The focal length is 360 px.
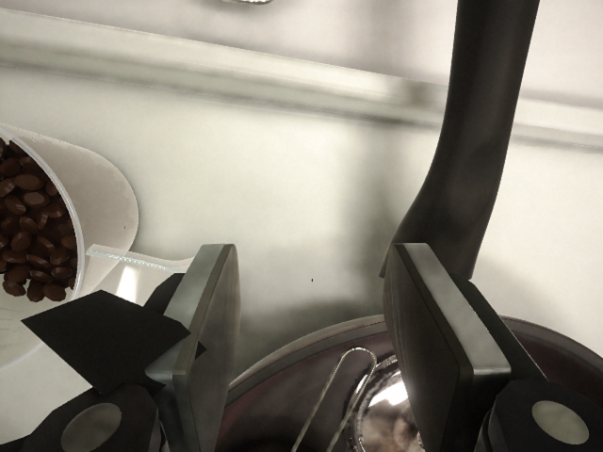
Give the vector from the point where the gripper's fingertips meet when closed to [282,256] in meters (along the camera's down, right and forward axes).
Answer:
(0.006, -0.014, 0.121)

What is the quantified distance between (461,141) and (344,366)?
0.484 feet

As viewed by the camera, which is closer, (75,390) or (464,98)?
(464,98)

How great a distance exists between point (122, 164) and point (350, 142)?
0.395ft

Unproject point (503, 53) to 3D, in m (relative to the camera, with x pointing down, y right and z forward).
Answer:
(-0.057, 0.066, 0.116)

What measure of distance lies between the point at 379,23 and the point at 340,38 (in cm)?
2.3

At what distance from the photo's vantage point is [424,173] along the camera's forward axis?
0.205 m

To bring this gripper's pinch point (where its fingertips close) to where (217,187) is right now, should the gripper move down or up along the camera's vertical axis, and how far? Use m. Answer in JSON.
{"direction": "up", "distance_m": 0.032}

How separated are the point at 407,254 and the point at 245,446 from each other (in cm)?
20.0

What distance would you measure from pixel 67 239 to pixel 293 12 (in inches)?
6.08

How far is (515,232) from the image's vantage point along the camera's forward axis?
22.0 centimetres

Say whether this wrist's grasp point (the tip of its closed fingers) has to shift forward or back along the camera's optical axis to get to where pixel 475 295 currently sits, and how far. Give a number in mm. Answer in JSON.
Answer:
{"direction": "back", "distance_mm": 17}

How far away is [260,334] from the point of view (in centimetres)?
20.8

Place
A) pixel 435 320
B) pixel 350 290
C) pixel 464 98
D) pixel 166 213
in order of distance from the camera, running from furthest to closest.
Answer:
1. pixel 350 290
2. pixel 166 213
3. pixel 464 98
4. pixel 435 320

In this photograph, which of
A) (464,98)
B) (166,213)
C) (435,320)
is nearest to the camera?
(435,320)

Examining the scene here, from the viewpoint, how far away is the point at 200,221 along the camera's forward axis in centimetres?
19.3

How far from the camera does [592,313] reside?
23.7cm

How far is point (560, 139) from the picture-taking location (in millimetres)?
198

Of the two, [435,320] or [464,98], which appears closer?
[435,320]

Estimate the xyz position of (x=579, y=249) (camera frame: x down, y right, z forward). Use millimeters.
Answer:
(15, 179, 228)

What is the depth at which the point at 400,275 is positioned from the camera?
0.223 ft

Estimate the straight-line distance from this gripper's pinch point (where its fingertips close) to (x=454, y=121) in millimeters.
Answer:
85

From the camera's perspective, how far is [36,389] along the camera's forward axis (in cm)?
19.5

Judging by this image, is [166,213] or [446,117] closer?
[446,117]

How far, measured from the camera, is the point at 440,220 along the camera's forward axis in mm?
141

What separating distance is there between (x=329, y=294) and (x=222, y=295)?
15.1 centimetres

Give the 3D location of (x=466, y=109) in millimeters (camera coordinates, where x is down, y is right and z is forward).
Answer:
(-41, 58, 124)
